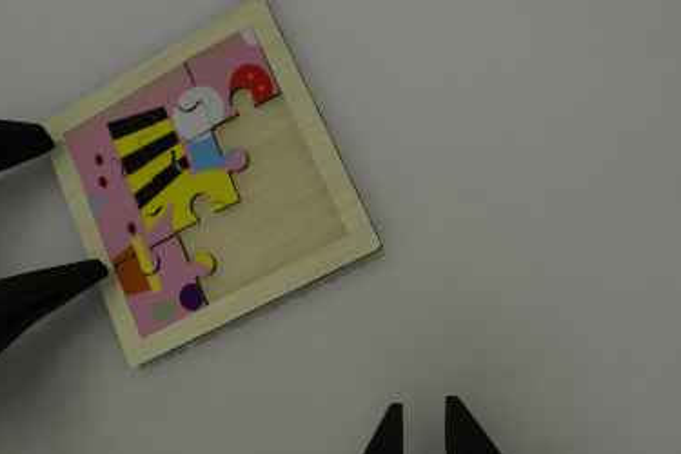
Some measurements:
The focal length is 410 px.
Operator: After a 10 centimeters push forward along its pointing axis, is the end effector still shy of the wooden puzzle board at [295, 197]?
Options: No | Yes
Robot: No
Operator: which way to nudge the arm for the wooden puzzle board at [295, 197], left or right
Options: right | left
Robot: left
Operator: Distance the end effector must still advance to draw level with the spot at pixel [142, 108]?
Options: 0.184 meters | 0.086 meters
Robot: 0.086 meters
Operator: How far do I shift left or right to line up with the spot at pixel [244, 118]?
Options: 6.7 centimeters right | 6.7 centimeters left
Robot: 6.7 centimeters left
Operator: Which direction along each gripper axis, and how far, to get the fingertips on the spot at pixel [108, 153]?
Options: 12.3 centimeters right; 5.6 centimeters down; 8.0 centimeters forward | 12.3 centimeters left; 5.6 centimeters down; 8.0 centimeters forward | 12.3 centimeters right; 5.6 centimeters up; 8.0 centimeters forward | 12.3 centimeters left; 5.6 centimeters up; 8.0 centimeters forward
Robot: 12.3 centimeters left; 5.6 centimeters up; 8.0 centimeters forward
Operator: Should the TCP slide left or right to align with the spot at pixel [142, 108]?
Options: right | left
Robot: left
